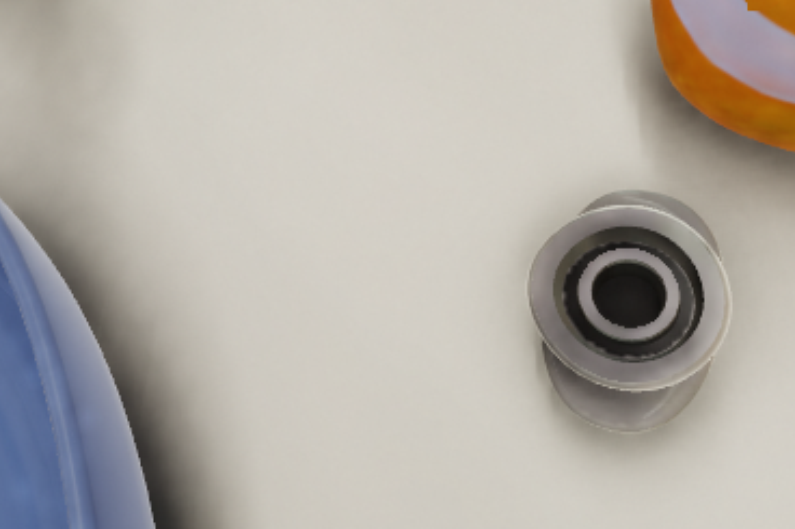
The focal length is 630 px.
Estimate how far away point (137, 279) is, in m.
0.127
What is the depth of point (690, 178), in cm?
9.0
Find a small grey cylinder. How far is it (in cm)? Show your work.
Pixel: (636, 301)
Opposite edges: (600, 196), (665, 423)
Size in the image = √((665 − 600)² + (423 − 196)²) = 236 px
Actual size ≈ 2.9 cm
Distance from the camera = focal length × actual size ÷ size in the image = 630 × 2.9 ÷ 236 = 7.7 cm
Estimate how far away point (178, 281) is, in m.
0.123
